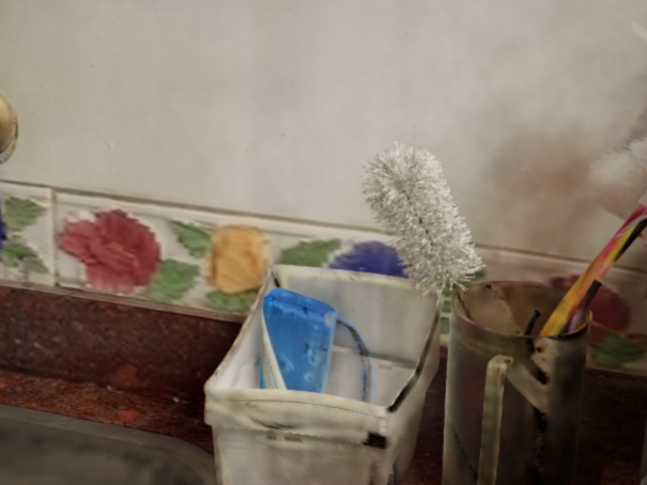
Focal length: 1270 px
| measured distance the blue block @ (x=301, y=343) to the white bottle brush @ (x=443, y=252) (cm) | 13.6 |
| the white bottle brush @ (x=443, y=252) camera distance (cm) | 83.1 |
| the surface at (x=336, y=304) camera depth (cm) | 92.5 |
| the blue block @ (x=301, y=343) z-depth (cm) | 90.4 |
